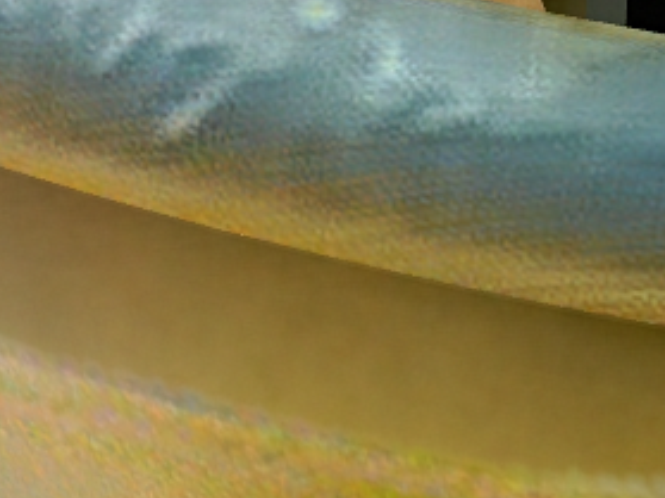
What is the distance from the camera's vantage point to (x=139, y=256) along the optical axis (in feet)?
1.56

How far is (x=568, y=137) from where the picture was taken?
1.438 feet

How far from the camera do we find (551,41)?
441 mm

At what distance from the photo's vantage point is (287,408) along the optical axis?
1.567ft

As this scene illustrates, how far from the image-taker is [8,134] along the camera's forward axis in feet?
1.49

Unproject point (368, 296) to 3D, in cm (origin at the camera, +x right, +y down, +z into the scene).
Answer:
(0.2, 0.3, 46.7)

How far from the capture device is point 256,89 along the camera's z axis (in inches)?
17.53

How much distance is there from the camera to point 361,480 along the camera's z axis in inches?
18.84

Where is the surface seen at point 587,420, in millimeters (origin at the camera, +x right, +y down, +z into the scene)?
(16, 11, 466)

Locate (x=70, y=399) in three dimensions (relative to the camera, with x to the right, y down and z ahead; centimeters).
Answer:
(-1.8, 1.0, 49.0)

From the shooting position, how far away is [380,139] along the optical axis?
0.44 m

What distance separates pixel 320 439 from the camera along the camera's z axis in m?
0.48
